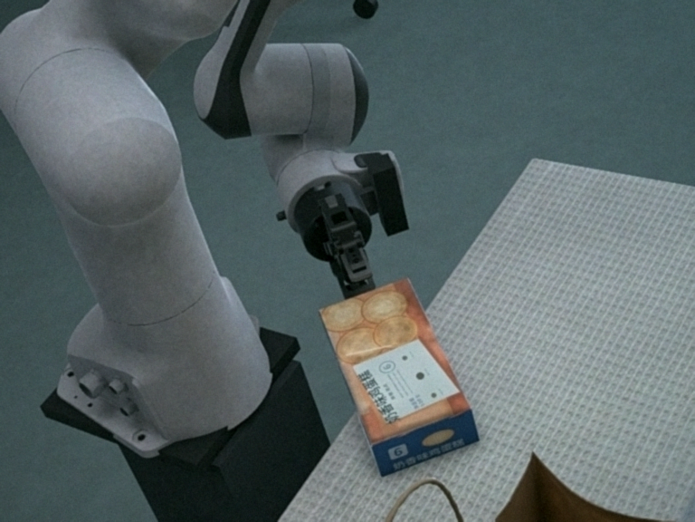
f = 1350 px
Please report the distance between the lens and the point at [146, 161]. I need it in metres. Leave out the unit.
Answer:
1.0
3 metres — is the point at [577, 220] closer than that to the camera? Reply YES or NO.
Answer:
YES
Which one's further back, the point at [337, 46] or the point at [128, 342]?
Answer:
point at [337, 46]
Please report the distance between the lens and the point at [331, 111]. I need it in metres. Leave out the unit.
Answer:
1.4
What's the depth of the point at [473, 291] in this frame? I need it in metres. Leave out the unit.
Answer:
1.3
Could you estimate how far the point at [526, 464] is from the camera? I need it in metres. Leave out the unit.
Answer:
1.2
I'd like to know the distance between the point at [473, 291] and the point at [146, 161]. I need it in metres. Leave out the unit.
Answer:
0.4
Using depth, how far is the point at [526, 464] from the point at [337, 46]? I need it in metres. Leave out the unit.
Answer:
0.5
